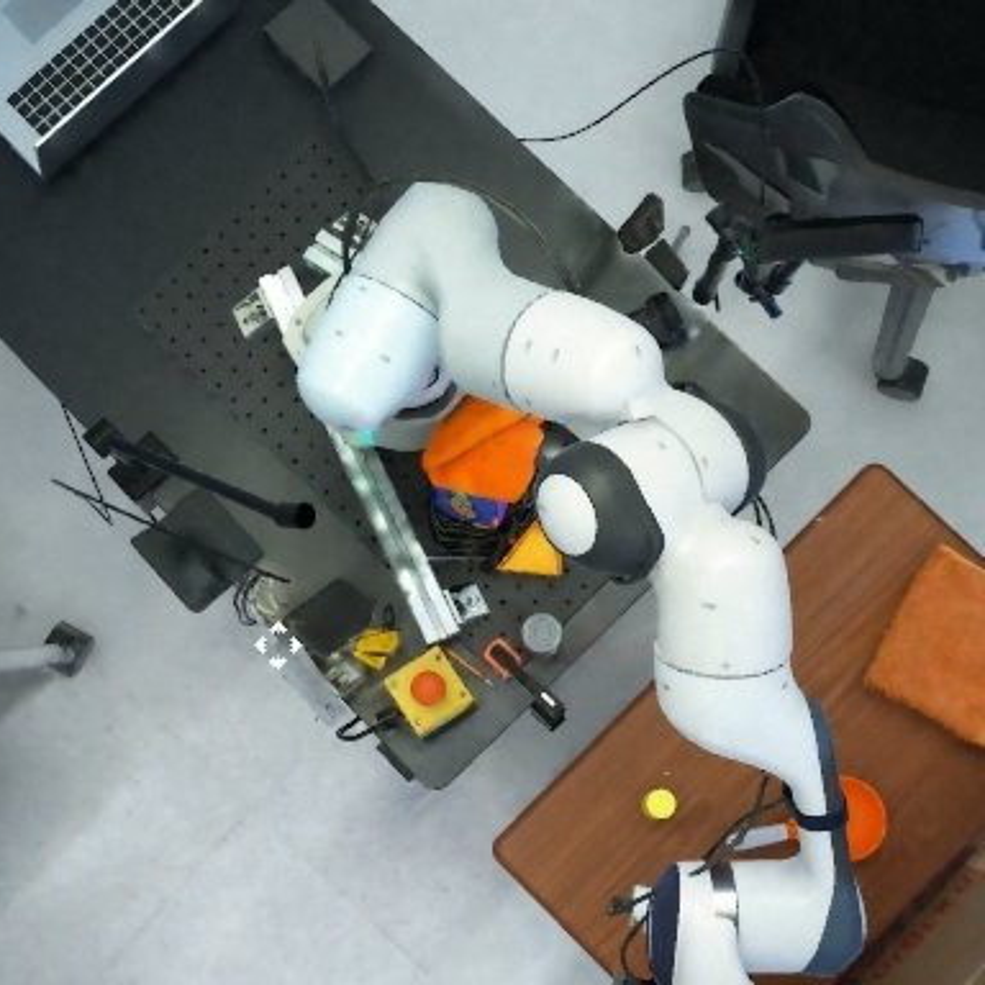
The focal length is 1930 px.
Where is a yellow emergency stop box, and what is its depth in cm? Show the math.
Pixel: (421, 706)
Opposite edges: (380, 724), (456, 673)
Size in the image = √((456 - 380)² + (724 - 673)²) = 92 px
Physical size ≈ 10.2 cm
Distance = focal length · physical size / size in the image = 1930 · 10.2 / 92 = 214.0 cm
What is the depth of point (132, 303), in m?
2.250
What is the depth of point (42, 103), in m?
2.290
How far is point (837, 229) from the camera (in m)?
1.889
